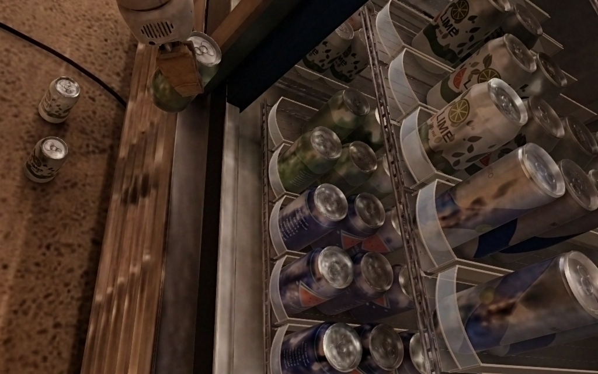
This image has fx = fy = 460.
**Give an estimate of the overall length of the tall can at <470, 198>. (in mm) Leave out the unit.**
113

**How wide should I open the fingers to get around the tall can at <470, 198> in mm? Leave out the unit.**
52

